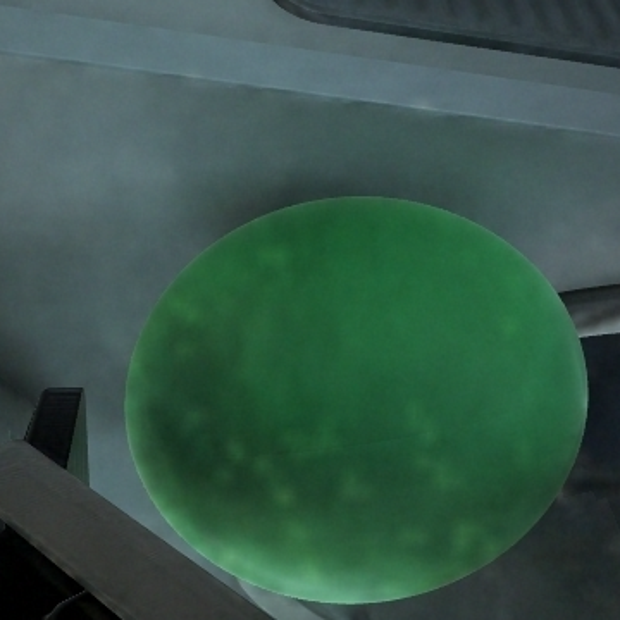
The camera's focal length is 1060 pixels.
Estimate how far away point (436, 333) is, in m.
0.140
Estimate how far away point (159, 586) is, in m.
0.089
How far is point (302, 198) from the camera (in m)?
0.179
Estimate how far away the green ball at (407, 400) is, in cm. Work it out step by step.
True span ≈ 6.6 cm
Opposite edges: (125, 400), (586, 400)
Apparent span = 586 − 125 = 461 px
Depth = focal length × true span ÷ apparent span = 1060 × 6.6 ÷ 461 = 15.2 cm
